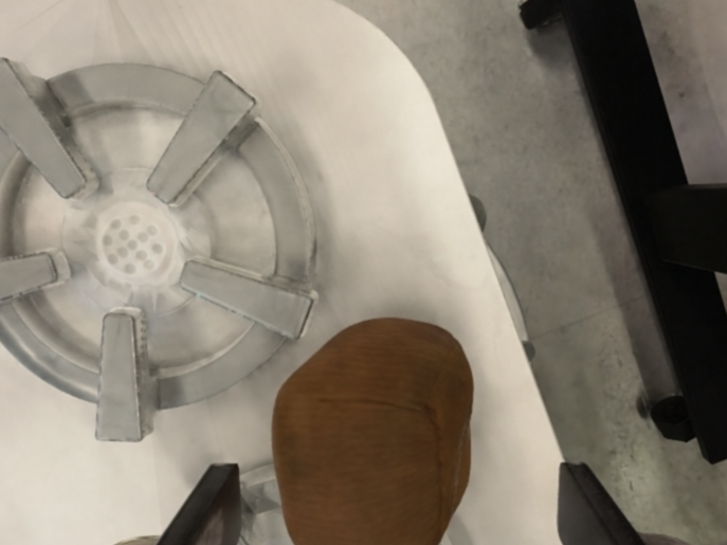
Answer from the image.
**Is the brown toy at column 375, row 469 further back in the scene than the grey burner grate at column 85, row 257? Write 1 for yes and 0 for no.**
0

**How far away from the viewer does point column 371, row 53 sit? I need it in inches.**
about 7.5 in

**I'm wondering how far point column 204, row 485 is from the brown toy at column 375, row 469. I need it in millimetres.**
about 44 mm

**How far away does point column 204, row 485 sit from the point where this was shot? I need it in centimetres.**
about 12.5 cm

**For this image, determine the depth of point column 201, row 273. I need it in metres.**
about 0.181 m

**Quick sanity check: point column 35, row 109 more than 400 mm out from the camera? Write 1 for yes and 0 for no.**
0

